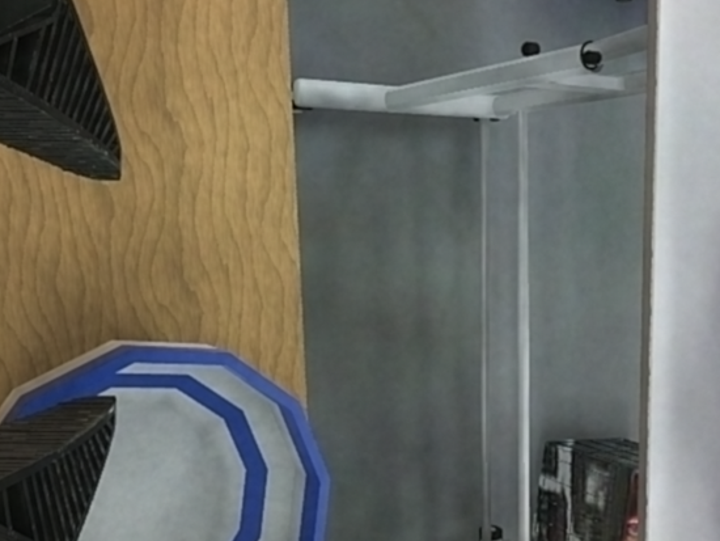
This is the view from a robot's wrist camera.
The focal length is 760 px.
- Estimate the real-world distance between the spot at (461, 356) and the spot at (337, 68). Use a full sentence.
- The Euclidean distance from the spot at (461, 356) to the spot at (337, 68) measures 2 ft.
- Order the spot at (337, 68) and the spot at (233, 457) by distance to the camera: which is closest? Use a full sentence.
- Looking at the spot at (337, 68) and the spot at (233, 457), what sits nearer the lens is the spot at (233, 457).
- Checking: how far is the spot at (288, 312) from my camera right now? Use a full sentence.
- From the lens, the spot at (288, 312) is about 1 ft away.
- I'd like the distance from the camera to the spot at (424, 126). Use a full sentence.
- The distance from the camera to the spot at (424, 126) is 5 ft.
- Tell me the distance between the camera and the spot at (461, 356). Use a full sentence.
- Looking through the camera, the spot at (461, 356) is about 5 ft away.
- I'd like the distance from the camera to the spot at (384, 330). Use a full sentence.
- The distance from the camera to the spot at (384, 330) comes out to 5 ft.
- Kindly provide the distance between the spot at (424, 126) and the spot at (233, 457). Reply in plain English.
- Straight-line distance, the spot at (424, 126) to the spot at (233, 457): 4 ft.
